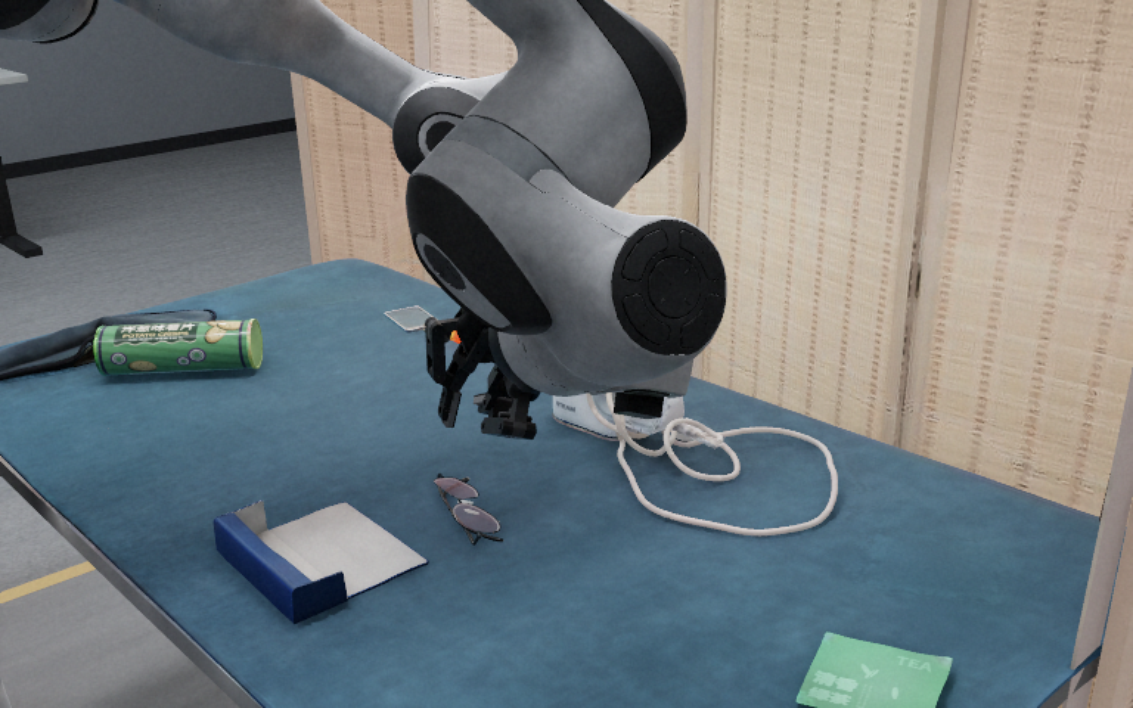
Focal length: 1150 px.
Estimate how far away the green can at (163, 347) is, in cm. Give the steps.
True span ≈ 19.3 cm
Edges: (94, 351), (246, 344)
Span in the image = √((246 − 94)² + (351 − 344)²) = 152 px
Depth = focal length × true span / span in the image = 1150 × 19.3 / 152 = 146.0 cm
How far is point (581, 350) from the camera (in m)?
0.614
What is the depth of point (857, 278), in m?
1.536
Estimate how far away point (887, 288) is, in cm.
148.8
